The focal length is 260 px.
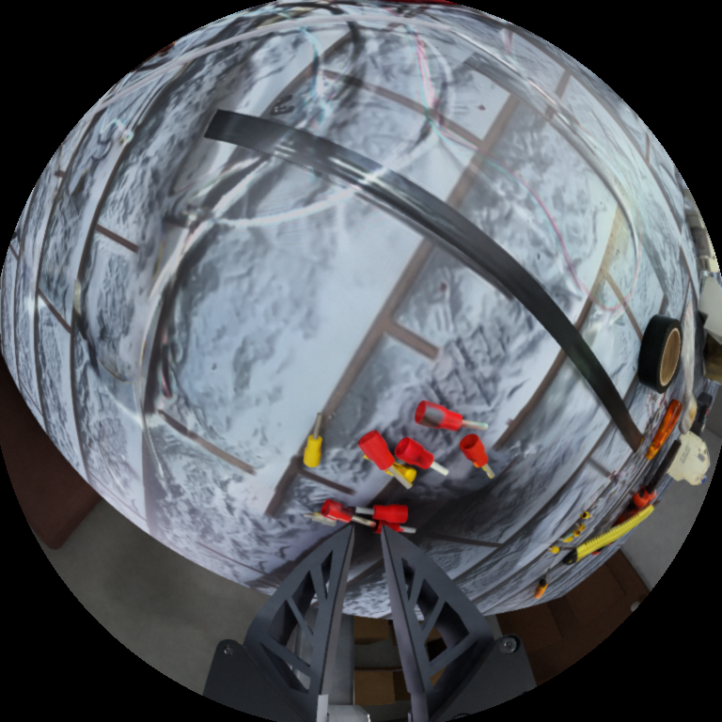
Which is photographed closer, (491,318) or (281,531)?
(491,318)

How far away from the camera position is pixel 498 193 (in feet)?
0.267

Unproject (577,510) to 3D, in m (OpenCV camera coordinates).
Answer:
(0.202, 0.139, 0.147)

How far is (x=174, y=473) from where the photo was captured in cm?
12.2

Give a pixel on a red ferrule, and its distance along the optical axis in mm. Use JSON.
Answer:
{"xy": [430, 415], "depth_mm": 98}

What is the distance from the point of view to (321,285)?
0.093 m

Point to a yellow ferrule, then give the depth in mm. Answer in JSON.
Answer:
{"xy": [314, 447], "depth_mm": 107}

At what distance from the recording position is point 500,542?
14.8 centimetres

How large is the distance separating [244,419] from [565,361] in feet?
0.539

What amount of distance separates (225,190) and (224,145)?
0.025 m

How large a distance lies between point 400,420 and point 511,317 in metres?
0.068

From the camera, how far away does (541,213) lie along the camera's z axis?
8.3cm

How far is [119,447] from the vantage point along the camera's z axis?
119 millimetres

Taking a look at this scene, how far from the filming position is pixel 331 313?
0.097 m

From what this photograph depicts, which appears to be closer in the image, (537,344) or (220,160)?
(220,160)

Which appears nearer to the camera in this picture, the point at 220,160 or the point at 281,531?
the point at 220,160

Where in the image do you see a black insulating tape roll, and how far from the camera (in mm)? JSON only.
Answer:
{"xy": [648, 368], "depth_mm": 95}

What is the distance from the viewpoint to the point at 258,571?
0.511 ft

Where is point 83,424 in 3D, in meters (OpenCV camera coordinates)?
(-0.228, 0.052, 0.115)

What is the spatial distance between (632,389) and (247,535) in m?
0.300
